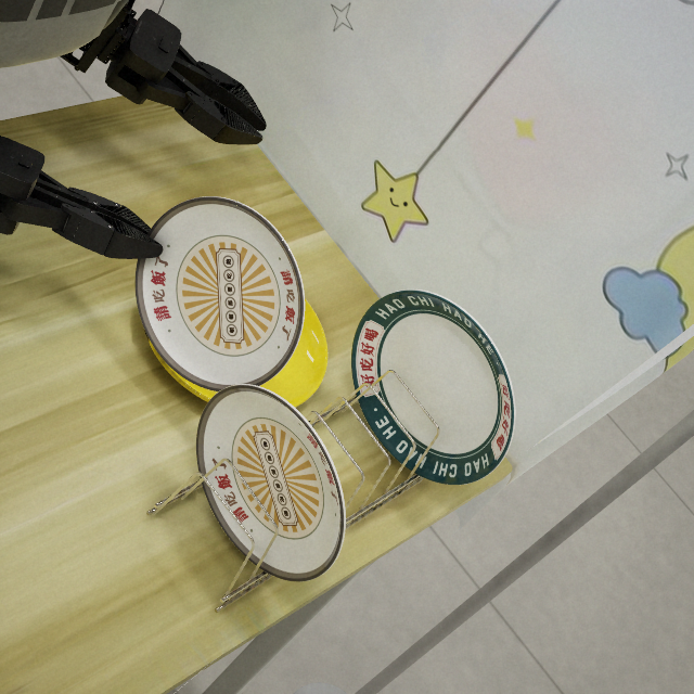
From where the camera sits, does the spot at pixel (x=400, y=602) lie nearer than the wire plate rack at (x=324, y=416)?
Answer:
No
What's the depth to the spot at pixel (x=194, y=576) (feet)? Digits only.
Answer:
3.4
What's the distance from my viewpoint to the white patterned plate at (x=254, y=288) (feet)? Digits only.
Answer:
3.5
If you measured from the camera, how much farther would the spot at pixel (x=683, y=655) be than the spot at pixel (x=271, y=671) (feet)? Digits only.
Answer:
1.3
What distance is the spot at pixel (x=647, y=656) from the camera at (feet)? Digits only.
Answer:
7.3
